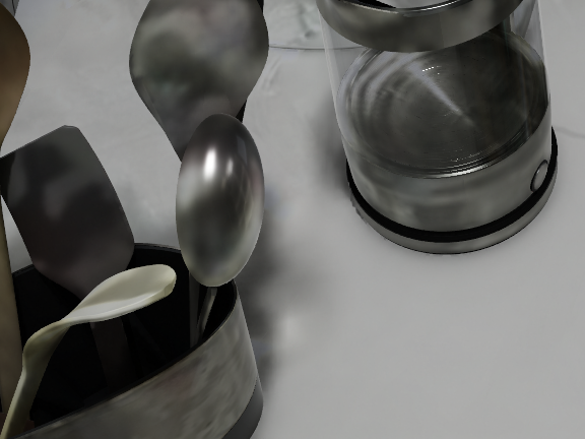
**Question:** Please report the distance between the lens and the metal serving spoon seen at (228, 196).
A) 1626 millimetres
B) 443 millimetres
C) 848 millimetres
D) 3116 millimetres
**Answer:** B

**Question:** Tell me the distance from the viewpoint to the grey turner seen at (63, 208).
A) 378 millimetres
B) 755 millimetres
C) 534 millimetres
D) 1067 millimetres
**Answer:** C

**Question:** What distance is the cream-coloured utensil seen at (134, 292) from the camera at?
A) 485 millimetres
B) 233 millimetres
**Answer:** A

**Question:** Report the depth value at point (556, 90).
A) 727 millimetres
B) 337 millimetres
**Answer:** A

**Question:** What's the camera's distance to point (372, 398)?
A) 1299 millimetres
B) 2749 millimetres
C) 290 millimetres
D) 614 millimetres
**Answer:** D

